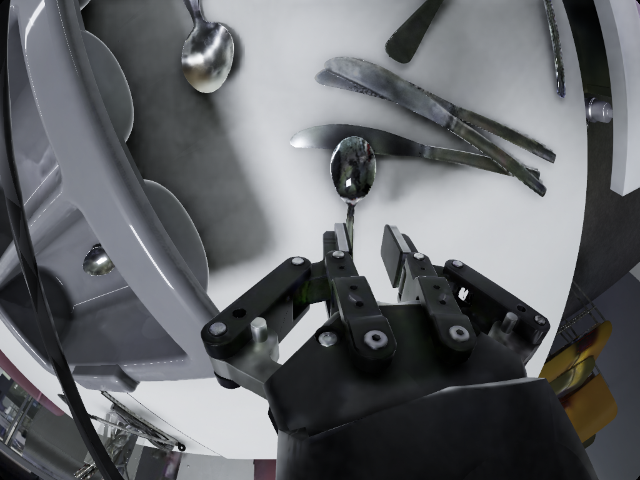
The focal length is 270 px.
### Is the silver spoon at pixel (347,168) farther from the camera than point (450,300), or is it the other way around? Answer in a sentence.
Measured from the camera, the farther of the silver spoon at pixel (347,168) and point (450,300) is the silver spoon at pixel (347,168).

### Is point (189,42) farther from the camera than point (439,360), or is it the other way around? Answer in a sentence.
Measured from the camera, the farther of point (189,42) and point (439,360) is point (189,42).

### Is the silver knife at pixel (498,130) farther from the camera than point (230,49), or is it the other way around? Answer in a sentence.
Measured from the camera, the farther of the silver knife at pixel (498,130) and point (230,49) is the silver knife at pixel (498,130).

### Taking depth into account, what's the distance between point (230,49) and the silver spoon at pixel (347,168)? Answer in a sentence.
Going straight from point (230,49) to the silver spoon at pixel (347,168) covers 11.1 cm.

